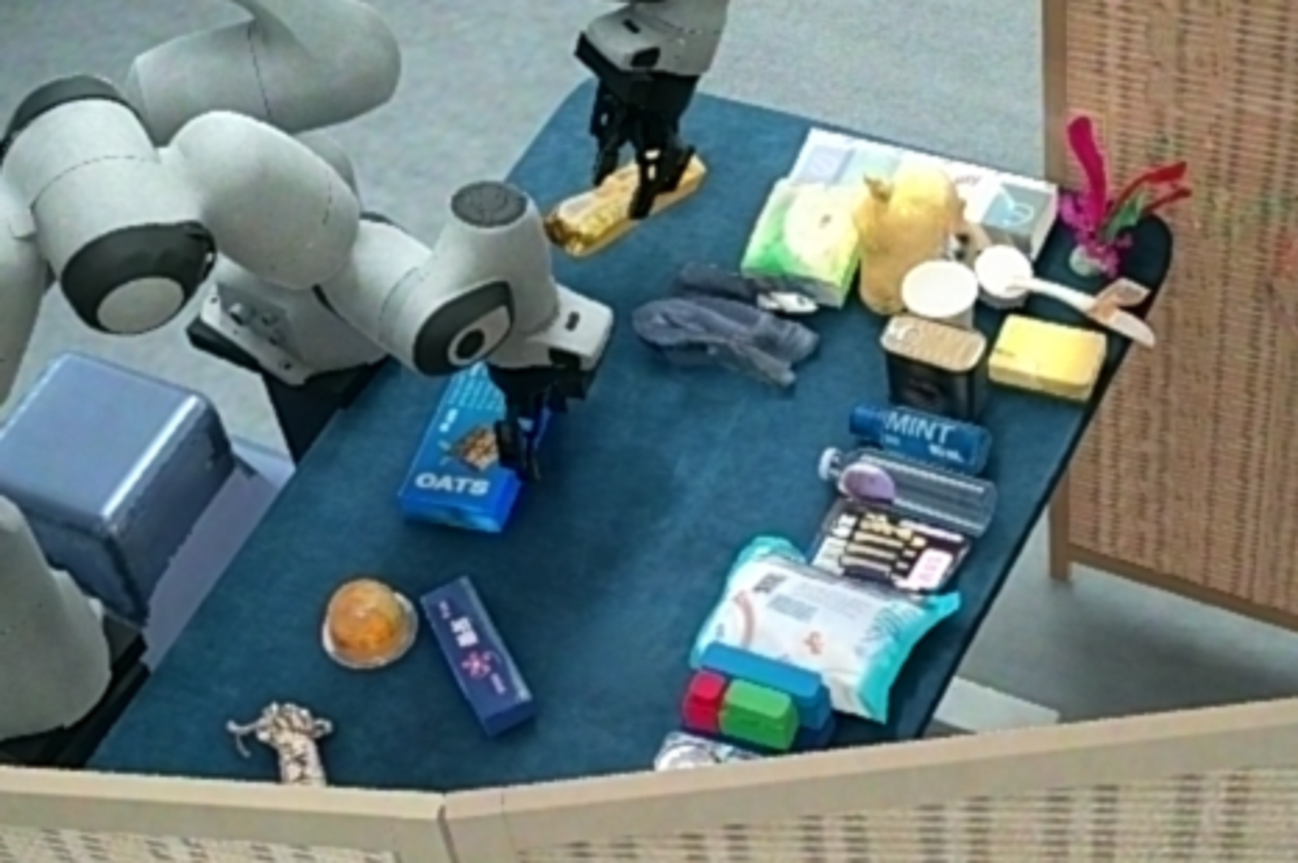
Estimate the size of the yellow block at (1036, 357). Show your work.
Physical span ~ 10.5 cm
Opposite edges: (994, 349), (1099, 370)
Span in pixels = sqrt((1099 - 994)**2 + (370 - 349)**2) = 107 px
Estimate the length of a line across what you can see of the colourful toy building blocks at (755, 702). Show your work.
Physical span ~ 14.0 cm
Opposite edges: (690, 684), (835, 726)
Span in pixels = sqrt((835 - 690)**2 + (726 - 684)**2) = 151 px
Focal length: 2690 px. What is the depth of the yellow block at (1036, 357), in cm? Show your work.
Depth = focal length * physical span / span in pixels = 2690 * 10.5 / 107 = 264.0 cm
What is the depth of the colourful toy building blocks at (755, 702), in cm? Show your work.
Depth = focal length * physical span / span in pixels = 2690 * 14.0 / 151 = 249.4 cm
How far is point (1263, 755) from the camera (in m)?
1.286
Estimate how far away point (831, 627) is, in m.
2.434
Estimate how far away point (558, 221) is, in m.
2.707
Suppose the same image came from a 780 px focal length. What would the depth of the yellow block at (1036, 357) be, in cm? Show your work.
Depth = focal length * physical span / span in pixels = 780 * 10.5 / 107 = 76.5 cm
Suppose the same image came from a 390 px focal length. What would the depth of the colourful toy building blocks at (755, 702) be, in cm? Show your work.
Depth = focal length * physical span / span in pixels = 390 * 14.0 / 151 = 36.2 cm
